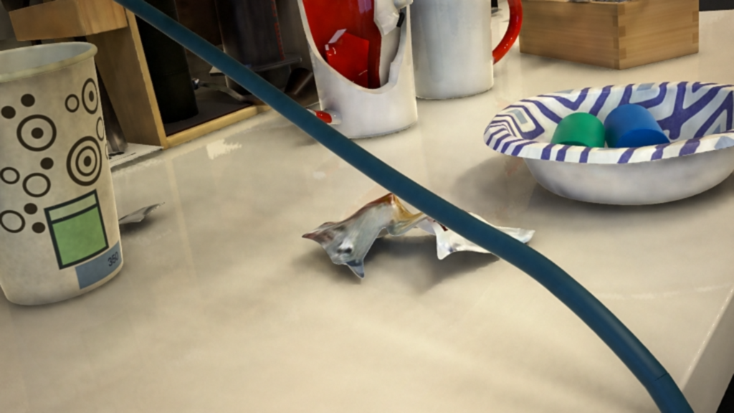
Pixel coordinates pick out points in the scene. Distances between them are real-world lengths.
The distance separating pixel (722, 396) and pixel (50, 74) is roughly 31cm.
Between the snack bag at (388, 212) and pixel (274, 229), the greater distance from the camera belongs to pixel (274, 229).
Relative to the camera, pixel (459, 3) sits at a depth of 64cm.
